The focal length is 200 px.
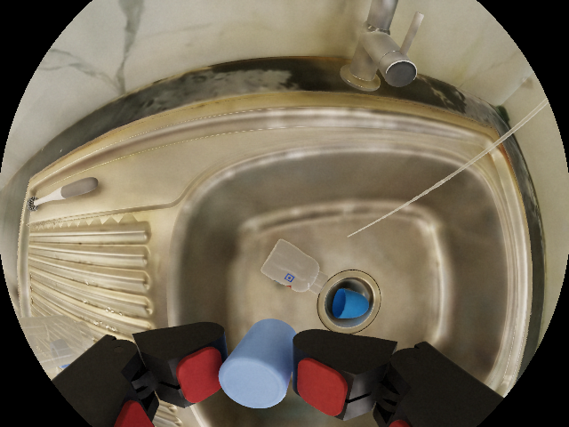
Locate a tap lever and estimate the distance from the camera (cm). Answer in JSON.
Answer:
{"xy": [404, 49], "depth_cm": 8.8}

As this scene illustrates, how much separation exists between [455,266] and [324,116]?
33.8 centimetres

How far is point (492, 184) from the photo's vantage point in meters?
0.164

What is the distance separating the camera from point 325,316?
0.294 metres

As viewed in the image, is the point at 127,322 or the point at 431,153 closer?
the point at 127,322

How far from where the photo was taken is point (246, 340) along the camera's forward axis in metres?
0.101

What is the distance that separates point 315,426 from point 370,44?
17.23 inches

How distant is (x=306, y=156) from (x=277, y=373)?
0.560ft

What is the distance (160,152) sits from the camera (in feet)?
0.565

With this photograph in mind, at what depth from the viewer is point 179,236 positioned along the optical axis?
0.154 metres

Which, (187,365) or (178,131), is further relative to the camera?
(178,131)

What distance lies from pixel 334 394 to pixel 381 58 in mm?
211

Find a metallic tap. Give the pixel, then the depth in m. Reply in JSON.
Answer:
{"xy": [380, 17], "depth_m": 0.091}

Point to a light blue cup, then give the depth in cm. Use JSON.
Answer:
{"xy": [270, 352], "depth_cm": 8.6}

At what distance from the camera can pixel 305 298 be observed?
0.989 feet

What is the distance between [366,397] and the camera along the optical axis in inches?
2.34

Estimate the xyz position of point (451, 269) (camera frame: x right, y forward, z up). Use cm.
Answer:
(30.7, 26.4, -10.2)

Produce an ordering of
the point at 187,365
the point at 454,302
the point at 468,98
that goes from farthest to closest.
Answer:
the point at 454,302, the point at 468,98, the point at 187,365

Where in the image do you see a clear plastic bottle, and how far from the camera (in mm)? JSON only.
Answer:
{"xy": [296, 271], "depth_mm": 254}

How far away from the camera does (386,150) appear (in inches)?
7.06

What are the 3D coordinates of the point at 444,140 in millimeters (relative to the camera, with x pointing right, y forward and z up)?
(198, 176, 89)

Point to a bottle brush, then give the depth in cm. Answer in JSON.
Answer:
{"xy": [76, 187], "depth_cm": 14.4}
